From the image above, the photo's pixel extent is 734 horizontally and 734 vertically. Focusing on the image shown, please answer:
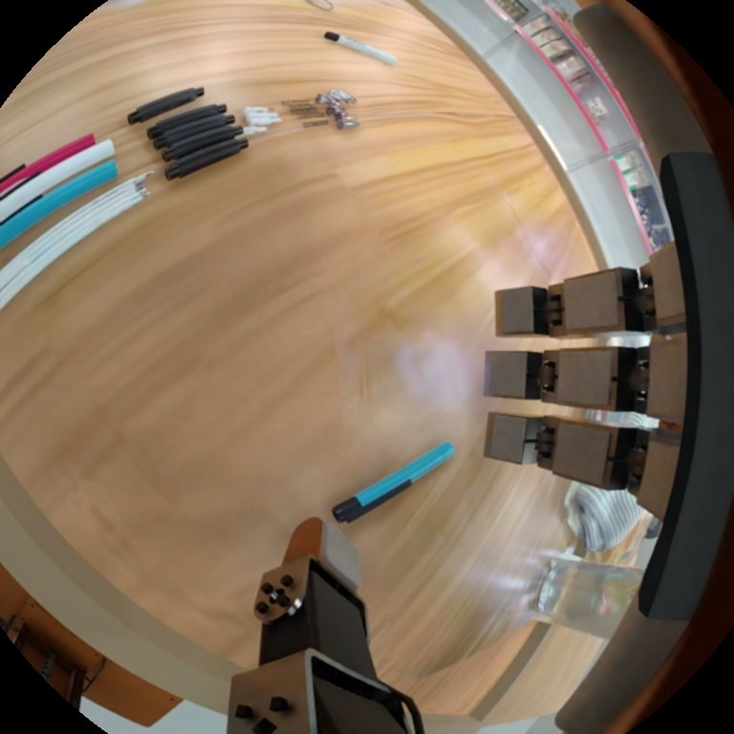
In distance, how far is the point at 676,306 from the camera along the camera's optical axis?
0.07 meters

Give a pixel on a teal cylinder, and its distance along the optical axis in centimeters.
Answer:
[363,498], 14.3 centimeters

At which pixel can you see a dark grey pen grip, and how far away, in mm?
(212, 156), 116 mm

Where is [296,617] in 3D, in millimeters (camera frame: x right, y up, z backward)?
(-20, -70, -65)

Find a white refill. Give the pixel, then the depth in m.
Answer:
(90, 215), 0.088 m

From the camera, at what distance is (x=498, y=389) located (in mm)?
174

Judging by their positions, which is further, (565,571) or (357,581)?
(565,571)

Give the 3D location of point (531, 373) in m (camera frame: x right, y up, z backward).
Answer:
(0.096, -0.004, -0.163)

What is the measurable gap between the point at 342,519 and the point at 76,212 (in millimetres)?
193

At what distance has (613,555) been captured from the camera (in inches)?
14.42

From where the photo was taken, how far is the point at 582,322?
12.9cm

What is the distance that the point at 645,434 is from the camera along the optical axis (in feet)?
0.32

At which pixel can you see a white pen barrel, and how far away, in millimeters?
(105,150), 86 millimeters

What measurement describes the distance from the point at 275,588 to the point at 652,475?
142 millimetres

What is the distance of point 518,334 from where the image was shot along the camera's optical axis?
0.545 feet

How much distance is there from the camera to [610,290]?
11.2 cm

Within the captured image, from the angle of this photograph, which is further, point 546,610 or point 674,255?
point 546,610

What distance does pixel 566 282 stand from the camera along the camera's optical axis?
137 millimetres

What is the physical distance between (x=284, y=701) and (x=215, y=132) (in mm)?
214

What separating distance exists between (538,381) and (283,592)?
0.17m

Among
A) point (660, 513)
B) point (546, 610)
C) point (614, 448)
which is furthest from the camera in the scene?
point (546, 610)
